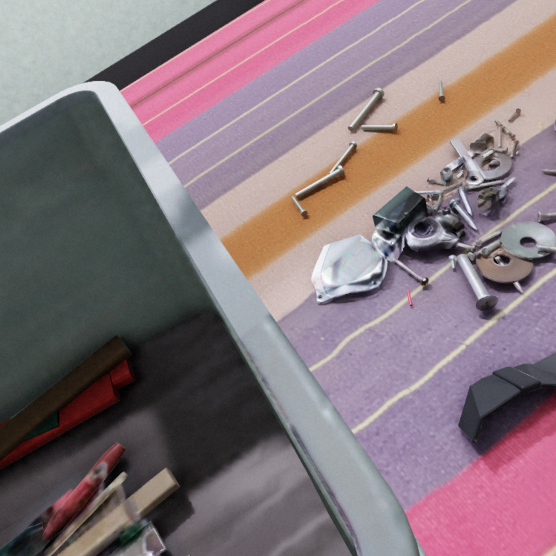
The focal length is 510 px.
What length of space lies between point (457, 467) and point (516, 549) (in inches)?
1.50

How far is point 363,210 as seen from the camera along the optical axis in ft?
1.160

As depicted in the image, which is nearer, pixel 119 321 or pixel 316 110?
pixel 119 321

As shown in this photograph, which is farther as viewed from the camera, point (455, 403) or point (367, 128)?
point (367, 128)

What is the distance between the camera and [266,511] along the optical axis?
0.714 ft

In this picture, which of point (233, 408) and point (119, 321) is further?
point (119, 321)

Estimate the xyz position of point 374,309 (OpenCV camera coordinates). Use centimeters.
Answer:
(5.7, 1.9, 30.1)

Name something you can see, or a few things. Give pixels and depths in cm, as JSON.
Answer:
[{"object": "shiny silver metal plate", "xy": [360, 259], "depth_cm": 31.4}, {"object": "dark rectangular block", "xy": [387, 216], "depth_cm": 31.2}, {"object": "beige rectangular rod", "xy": [159, 491], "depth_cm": 22.3}, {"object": "silver bolt", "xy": [484, 297], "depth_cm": 27.0}, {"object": "brown washer", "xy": [522, 264], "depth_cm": 28.4}, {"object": "dark grey wristwatch", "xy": [547, 370], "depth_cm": 24.5}]

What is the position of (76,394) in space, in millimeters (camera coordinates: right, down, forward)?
(-107, 62, 274)

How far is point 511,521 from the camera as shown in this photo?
215 mm

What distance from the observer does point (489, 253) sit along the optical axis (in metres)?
0.288

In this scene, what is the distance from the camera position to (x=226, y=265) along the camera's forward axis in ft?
0.388

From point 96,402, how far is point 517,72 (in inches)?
14.78

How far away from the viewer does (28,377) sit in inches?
11.00

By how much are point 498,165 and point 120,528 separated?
0.301 metres

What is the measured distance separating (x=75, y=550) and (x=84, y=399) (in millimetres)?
76

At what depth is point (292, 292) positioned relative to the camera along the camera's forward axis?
32.9cm

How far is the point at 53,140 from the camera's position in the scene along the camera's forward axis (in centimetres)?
21.4
